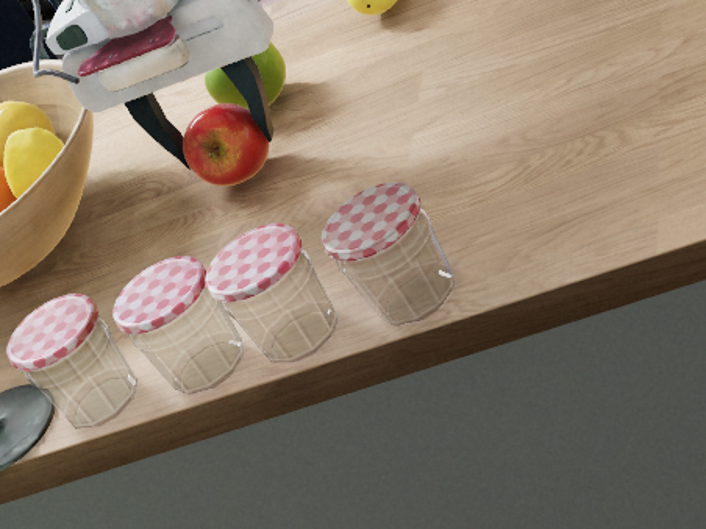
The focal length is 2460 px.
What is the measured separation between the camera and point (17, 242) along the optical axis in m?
2.34

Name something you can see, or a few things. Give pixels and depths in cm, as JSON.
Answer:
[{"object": "glass jar", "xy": [403, 275], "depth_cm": 201.5}, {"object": "red apple", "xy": [213, 136], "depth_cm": 232.6}]

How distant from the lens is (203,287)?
208.2 cm

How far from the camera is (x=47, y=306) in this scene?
2171mm

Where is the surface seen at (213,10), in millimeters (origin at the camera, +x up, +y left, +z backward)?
(232, 128, -2248)

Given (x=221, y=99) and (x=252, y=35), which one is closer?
(x=252, y=35)

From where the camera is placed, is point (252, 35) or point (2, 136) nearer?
point (252, 35)

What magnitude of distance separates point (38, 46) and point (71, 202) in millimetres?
154

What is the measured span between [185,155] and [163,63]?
0.14 m

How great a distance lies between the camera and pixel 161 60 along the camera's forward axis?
7.298 ft

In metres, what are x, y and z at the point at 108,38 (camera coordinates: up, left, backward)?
(0.209, 0.226, -2.276)

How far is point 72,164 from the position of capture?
7.726ft

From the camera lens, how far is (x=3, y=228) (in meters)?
2.31

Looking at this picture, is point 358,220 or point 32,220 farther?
point 32,220

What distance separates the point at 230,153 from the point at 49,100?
282mm

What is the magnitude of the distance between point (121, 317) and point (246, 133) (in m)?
0.30

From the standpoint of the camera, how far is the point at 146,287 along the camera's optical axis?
2113mm

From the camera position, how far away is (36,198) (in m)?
2.32
